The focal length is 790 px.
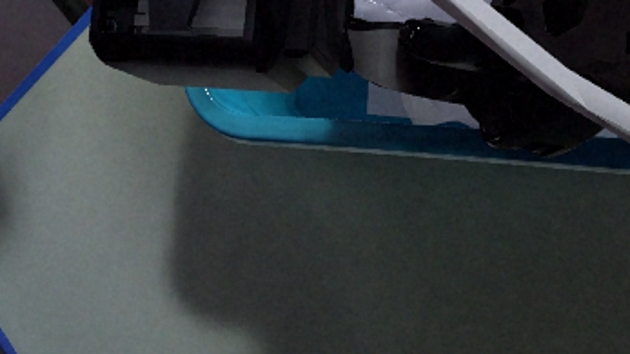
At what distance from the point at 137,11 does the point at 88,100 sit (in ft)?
1.074

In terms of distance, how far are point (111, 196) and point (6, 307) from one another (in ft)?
0.308

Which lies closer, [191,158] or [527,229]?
[527,229]

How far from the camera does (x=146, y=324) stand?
1.377ft

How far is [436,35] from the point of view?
0.205 meters

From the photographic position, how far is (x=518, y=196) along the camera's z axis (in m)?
0.379

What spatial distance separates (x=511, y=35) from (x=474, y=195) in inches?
12.10

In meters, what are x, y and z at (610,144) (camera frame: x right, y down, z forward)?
(0.094, -0.011, 0.273)

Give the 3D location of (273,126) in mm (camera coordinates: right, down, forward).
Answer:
(-16, -19, 301)

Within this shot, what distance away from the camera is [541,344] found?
1.225ft

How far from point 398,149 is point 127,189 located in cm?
19.1

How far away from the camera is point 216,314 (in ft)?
1.346

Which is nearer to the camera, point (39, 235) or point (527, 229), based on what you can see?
point (527, 229)

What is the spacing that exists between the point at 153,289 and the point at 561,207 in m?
0.206

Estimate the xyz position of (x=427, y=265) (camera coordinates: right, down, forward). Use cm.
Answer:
(5.1, 4.1, 38.7)

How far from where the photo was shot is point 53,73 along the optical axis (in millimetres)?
443

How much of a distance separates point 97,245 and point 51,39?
31.21 inches

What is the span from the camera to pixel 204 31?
0.121 metres

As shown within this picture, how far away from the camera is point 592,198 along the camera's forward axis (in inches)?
14.63

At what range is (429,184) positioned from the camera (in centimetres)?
38.9
